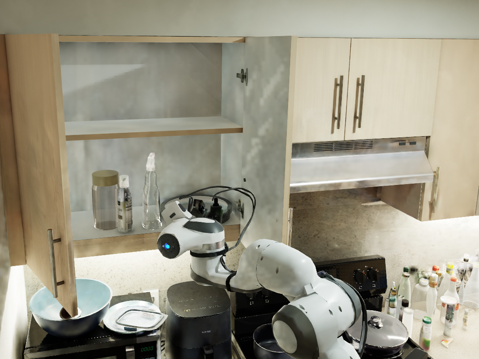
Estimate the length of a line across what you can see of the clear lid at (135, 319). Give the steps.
Physical size ≈ 18.9 cm
Opposite edges: (115, 319), (163, 321)
Size in the image = √((163 − 115)² + (321 − 319)²) = 48 px
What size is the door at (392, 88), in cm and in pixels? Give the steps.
Physical size ≈ 38.8 cm
Opposite edges: (389, 137), (396, 38)
Size in the image = √((396 − 389)² + (137 − 38)²) = 99 px
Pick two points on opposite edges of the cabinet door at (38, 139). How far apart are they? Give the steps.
Physical size ≈ 76.7 cm
Opposite edges: (31, 34), (50, 292)
Size in the image = √((50 − 31)² + (292 − 34)²) = 259 px
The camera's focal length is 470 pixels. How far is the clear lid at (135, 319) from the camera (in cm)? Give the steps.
Depth = focal length × physical size ÷ size in the image = 470 × 18.9 ÷ 48 = 185.1 cm
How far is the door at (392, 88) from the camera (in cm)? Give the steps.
Depth = focal length × physical size ÷ size in the image = 470 × 38.8 ÷ 99 = 184.2 cm
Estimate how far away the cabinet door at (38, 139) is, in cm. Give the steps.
Depth = focal length × physical size ÷ size in the image = 470 × 76.7 ÷ 259 = 139.2 cm
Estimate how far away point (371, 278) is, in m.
2.217
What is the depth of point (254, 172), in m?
1.636
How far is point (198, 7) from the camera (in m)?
1.610
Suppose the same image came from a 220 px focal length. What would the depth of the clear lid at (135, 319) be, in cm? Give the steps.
Depth = focal length × physical size ÷ size in the image = 220 × 18.9 ÷ 48 = 86.6 cm
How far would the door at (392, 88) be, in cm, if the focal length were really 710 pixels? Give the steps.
Depth = focal length × physical size ÷ size in the image = 710 × 38.8 ÷ 99 = 278.3 cm
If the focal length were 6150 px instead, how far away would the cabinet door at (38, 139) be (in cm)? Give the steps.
Depth = focal length × physical size ÷ size in the image = 6150 × 76.7 ÷ 259 = 1821.3 cm
